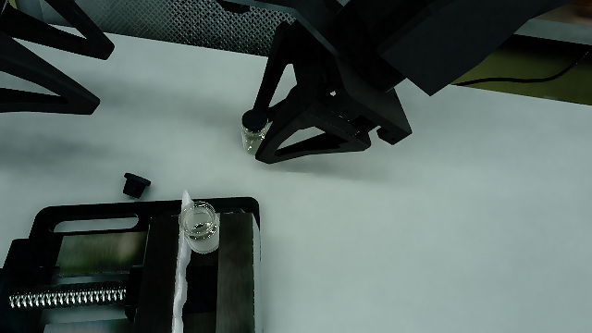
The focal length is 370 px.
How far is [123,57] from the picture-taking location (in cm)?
34.6

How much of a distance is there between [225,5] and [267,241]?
0.500 feet

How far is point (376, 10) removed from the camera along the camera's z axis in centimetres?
18.2

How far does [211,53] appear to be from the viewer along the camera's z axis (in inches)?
14.00

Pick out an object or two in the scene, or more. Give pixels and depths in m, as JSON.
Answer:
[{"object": "black rubber stopper", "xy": [132, 181], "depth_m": 0.258}, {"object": "black bench vise", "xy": [124, 253], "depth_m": 0.219}, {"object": "white padding strip", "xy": [178, 325], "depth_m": 0.188}, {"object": "glass vial", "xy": [196, 227], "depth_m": 0.229}]

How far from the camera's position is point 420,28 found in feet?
0.56

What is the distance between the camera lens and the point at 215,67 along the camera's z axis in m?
0.34

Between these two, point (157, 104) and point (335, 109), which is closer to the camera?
point (335, 109)

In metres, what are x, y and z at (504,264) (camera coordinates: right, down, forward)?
(0.145, 0.068, 0.254)

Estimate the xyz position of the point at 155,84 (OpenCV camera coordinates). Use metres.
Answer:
(-0.126, -0.074, 0.330)

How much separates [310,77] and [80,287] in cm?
16.9

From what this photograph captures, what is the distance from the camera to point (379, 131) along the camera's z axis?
0.22 m

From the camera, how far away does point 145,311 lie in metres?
0.18

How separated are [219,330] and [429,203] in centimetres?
17.7

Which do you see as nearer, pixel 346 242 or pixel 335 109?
pixel 335 109

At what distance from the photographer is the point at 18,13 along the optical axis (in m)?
0.23

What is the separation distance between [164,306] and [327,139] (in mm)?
143

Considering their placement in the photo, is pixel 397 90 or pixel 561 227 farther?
pixel 397 90
